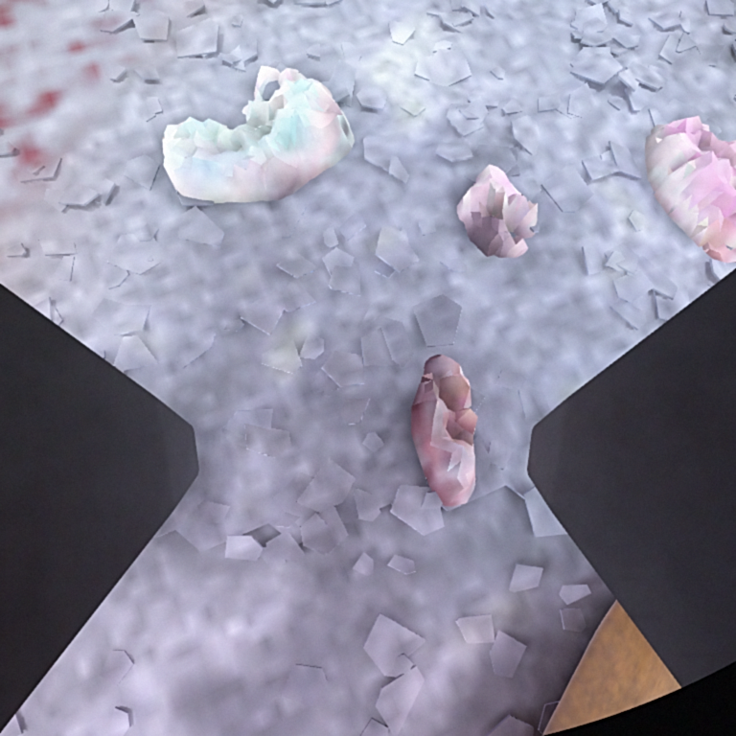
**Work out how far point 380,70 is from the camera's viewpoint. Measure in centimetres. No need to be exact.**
15

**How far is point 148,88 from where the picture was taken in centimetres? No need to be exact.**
14

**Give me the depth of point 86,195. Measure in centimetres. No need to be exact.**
13

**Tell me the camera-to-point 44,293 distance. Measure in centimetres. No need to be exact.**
13

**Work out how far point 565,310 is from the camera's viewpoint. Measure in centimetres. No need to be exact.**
13

